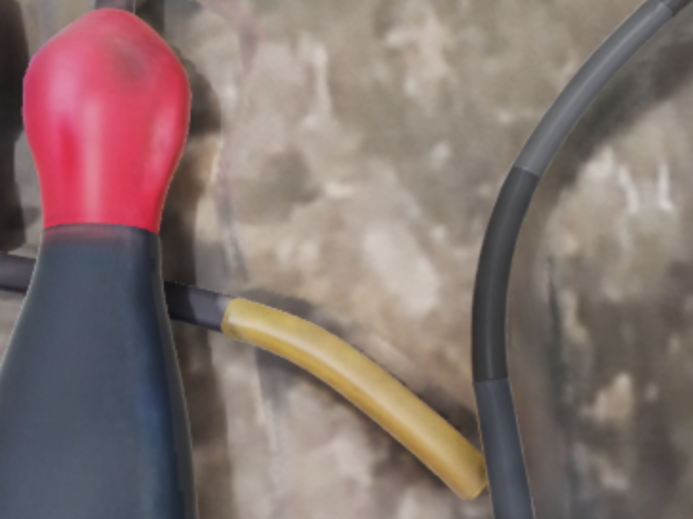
<question>What's the range from the camera to the spot at pixel (136, 291), in inches?</question>
<answer>6.6 inches.</answer>
<question>At what distance from the camera does the spot at pixel (248, 130) appear, in inches?</question>
<answer>7.8 inches.</answer>
<question>What's the distance between the spot at pixel (398, 78) and the spot at pixel (419, 345), in inches?</question>
<answer>1.8 inches.</answer>
<question>how far the spot at pixel (248, 130) from the spot at pixel (86, 0)
Use inches.</question>
<answer>1.5 inches.</answer>
<question>How far into the scene is the spot at pixel (398, 78), counting from the camera, in inches?</question>
<answer>8.0 inches.</answer>
<question>Can you measure the spot at pixel (136, 291) to the spot at pixel (402, 168), in inches?</question>
<answer>2.2 inches.</answer>
<question>Checking: how far is the spot at pixel (402, 168) from my camera right now, in inches?</question>
<answer>7.9 inches.</answer>
